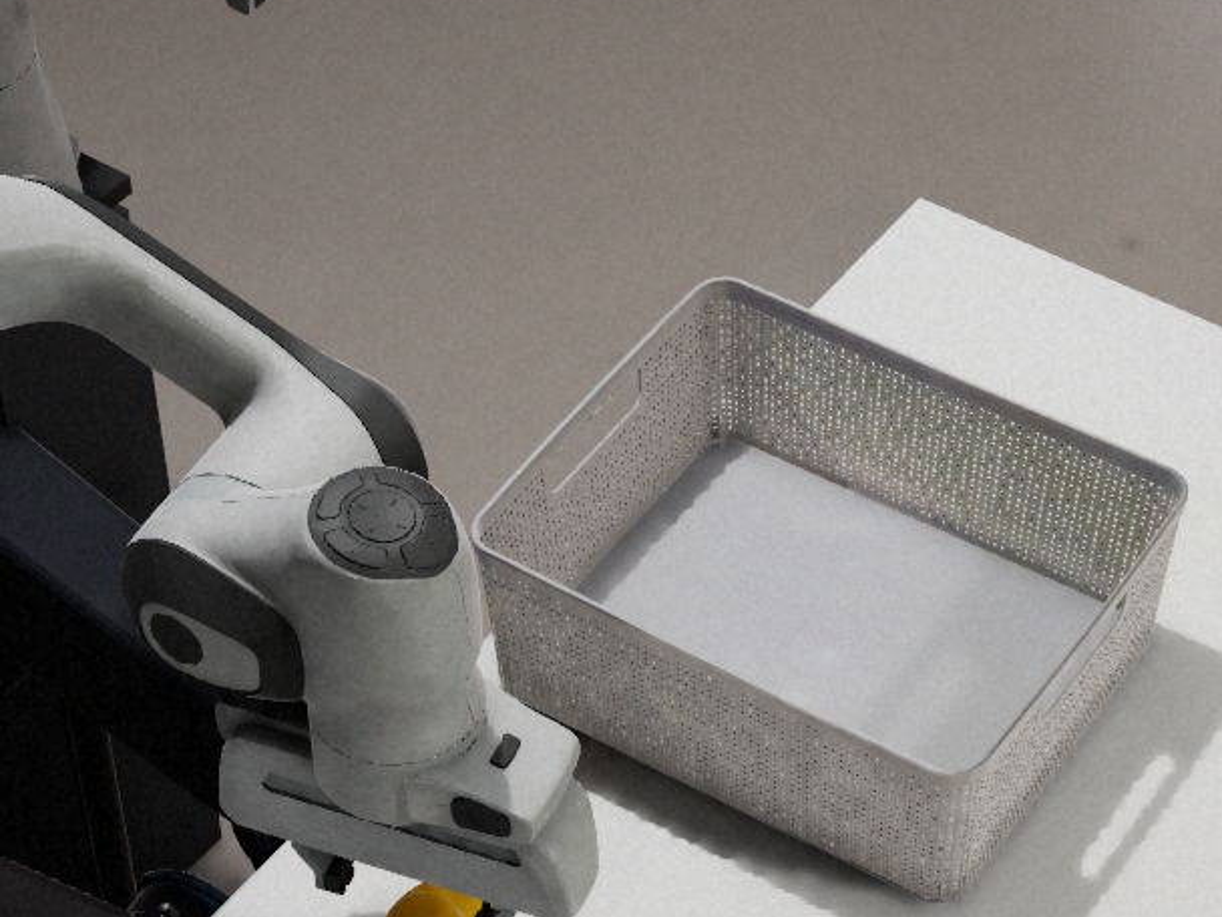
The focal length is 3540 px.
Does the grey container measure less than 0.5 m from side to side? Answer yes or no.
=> Yes.
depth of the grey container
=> About 2.16 m.
